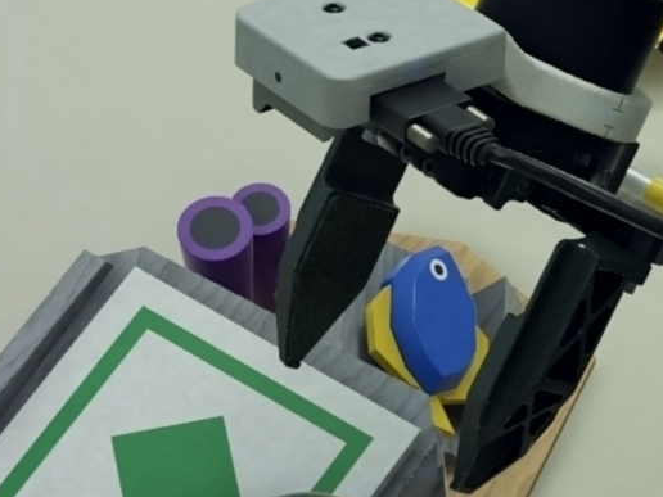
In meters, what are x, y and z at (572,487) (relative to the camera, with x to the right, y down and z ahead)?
(0.078, 0.077, 1.377)

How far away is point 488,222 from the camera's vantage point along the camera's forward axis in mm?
1430

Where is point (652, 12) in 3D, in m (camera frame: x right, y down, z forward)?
(0.086, -0.063, 1.147)

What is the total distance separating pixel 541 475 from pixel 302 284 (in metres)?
0.20

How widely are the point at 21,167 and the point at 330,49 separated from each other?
1.179ft

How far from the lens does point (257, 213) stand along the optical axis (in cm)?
136.8

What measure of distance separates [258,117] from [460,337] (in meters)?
0.13

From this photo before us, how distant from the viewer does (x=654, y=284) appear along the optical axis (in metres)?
1.42

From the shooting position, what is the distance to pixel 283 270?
120.4 cm

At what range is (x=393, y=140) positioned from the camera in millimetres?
1158

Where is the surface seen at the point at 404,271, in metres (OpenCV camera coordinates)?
(0.023, 0.007, 1.368)

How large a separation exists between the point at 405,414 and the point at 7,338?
0.621 ft

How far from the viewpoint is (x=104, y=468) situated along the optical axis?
4.145 feet

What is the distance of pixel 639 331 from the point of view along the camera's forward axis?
1406 mm

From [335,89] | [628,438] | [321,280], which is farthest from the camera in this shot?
[628,438]

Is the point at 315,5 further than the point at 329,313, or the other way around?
the point at 329,313

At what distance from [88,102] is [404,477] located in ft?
0.82

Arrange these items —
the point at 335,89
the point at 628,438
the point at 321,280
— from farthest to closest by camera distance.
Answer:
the point at 628,438 → the point at 321,280 → the point at 335,89

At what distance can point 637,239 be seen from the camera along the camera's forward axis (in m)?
1.14

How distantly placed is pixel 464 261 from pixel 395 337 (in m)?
0.07

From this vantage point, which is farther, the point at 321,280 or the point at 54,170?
the point at 54,170

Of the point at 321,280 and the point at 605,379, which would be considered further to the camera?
the point at 605,379

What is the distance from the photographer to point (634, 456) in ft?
4.54
